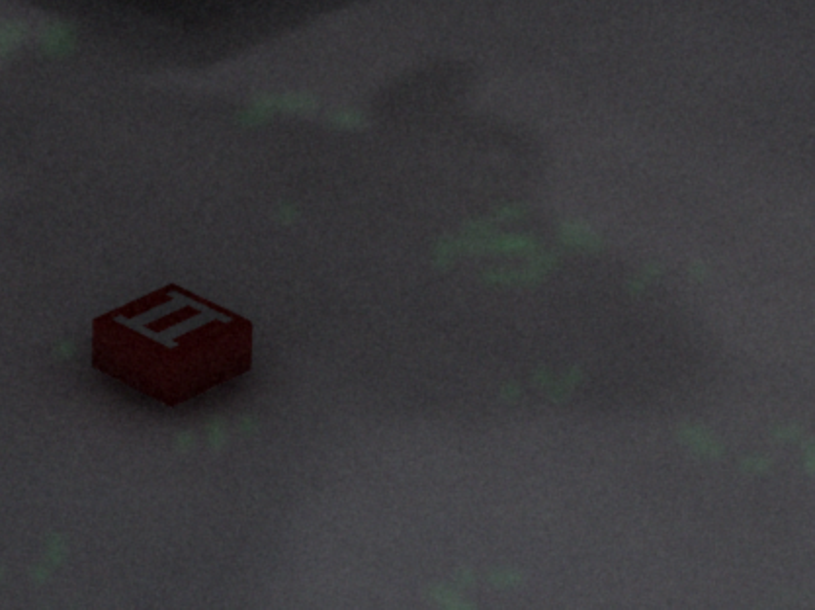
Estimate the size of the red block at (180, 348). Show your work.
Actual size ≈ 2.0 cm
Opposite edges: (107, 312), (236, 377)
Apparent size = √((236 − 107)² + (377 − 312)²) = 144 px
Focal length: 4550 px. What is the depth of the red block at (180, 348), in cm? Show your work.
Distance from the camera = focal length × actual size / apparent size = 4550 × 2.0 / 144 = 63.2 cm
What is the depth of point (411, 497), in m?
0.596
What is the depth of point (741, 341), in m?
0.636
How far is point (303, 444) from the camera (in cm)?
60.8
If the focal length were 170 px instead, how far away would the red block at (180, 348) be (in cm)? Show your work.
Distance from the camera = focal length × actual size / apparent size = 170 × 2.0 / 144 = 2.4 cm
